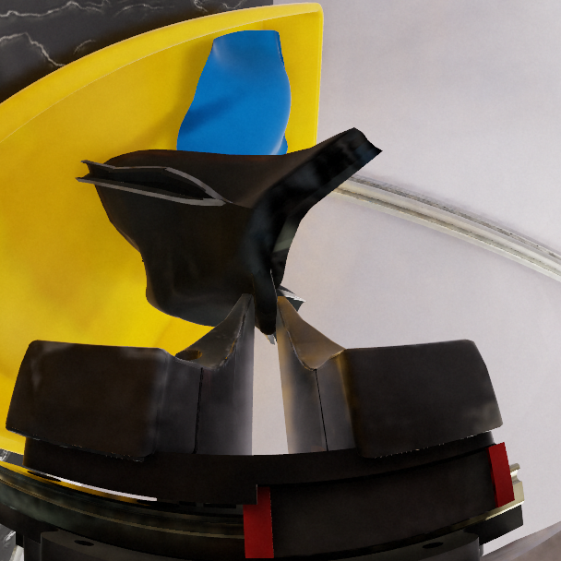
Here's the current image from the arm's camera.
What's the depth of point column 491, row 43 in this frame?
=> 7.6 inches.
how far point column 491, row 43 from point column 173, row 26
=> 12.3 inches.
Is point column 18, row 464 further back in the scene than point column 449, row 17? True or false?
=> False.
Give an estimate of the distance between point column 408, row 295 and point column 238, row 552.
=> 13.7 inches.
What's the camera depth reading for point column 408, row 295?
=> 13.2 inches.
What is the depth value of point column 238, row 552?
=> 1.0 inches.
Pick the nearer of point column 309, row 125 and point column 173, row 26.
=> Point column 173, row 26.
